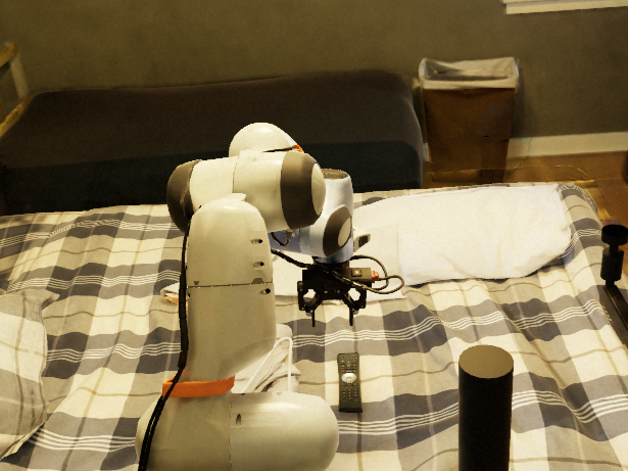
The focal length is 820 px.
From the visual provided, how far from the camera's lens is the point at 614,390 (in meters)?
1.640

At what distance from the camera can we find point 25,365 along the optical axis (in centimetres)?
182.4

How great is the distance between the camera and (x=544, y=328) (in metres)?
1.876

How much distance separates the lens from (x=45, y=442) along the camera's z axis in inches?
67.57

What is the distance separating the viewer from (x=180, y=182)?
3.594 feet

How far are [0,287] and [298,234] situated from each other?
1.121 metres

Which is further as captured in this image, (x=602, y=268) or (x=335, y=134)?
(x=335, y=134)

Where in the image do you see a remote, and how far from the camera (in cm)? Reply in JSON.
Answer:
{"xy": [349, 393], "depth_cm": 178.0}

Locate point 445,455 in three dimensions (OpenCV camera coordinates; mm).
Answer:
(247, 412, 1527)

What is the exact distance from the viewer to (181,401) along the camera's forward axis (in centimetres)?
99.1

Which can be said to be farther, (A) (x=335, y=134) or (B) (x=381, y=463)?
(A) (x=335, y=134)

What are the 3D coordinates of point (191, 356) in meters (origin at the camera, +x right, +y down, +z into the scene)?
(-0.150, 0.148, 1.004)

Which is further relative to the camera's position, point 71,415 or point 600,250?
point 600,250

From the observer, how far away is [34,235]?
2.511 metres

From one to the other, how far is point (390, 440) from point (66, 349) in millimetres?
844

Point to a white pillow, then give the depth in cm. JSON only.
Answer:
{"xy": [500, 233], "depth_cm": 213.8}

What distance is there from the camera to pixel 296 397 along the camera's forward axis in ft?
3.323

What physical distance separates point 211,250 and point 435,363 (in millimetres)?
999

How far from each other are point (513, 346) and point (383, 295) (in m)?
0.409
